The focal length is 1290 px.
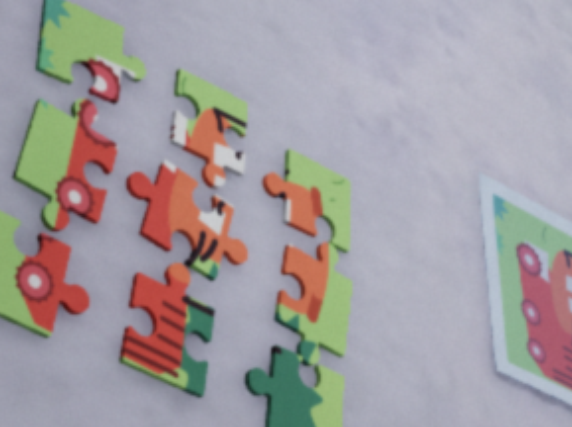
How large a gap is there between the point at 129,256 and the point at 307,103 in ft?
0.37

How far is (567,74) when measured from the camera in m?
0.61

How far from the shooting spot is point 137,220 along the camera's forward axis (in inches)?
15.43

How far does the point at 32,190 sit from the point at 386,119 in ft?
0.57

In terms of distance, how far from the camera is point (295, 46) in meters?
0.48

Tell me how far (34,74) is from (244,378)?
113mm

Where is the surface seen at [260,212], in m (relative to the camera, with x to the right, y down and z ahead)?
(-0.009, 0.000, 0.430)

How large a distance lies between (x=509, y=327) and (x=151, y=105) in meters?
0.17

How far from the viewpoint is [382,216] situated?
1.552 feet

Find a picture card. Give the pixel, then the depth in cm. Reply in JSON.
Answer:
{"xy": [555, 309], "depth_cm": 52.2}

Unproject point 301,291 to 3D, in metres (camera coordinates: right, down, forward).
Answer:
(0.005, 0.026, 0.427)

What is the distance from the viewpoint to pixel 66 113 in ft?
1.27

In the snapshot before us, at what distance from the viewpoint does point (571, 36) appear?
622 mm

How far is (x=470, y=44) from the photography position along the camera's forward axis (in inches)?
22.01

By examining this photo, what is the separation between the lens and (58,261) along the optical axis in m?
0.36
